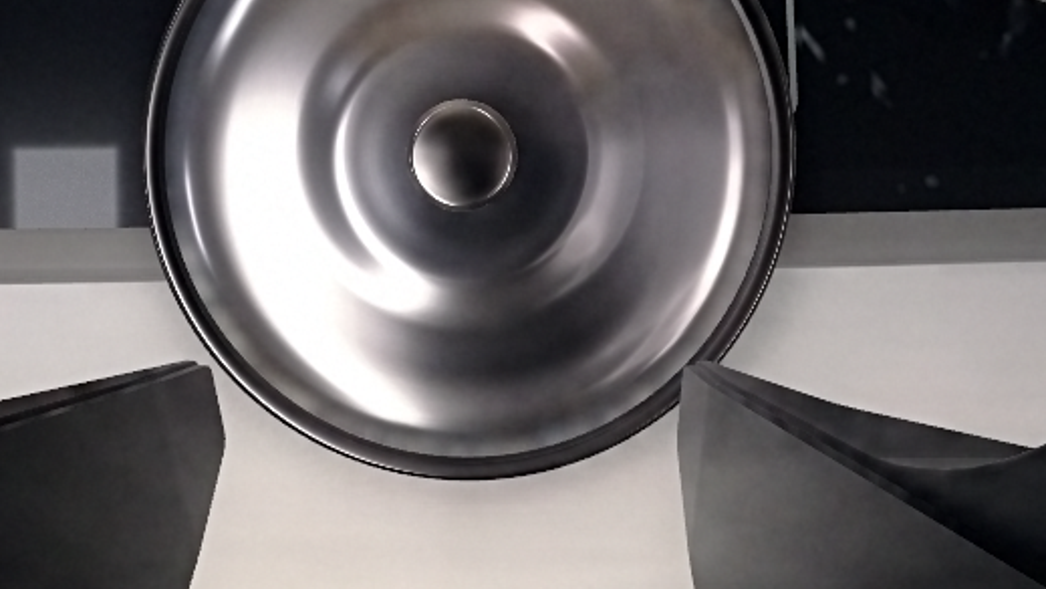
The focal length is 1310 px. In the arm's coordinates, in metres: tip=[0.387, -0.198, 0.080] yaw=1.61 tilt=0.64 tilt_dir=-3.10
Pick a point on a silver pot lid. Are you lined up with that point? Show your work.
Silver pot lid: at (531, 154)
Going straight down, the gripper lands at: (472, 328)
Error right in the image ≈ 0.008 m
Error up in the image ≈ 0.024 m
Image right, in the arm's axes = (cos(yaw), sin(yaw)) = (cos(1.61), sin(1.61)) = (-0.039, 0.999)
Image up, in the arm's axes = (-sin(yaw), cos(yaw)) = (-0.999, -0.039)
Move = error right · image right + error up · image up = 0.008 · (-0.039, 0.999) + 0.024 · (-0.999, -0.039) = (-0.024, 0.007) m
New position = tip + move = (0.387, -0.198) + (-0.024, 0.007) = (0.363, -0.191) m
Distance to move = √((-0.024)² + 0.007²) = 0.025 m
Lined up (within 0.02 m)? 0.025 ≥ 0.02, so no
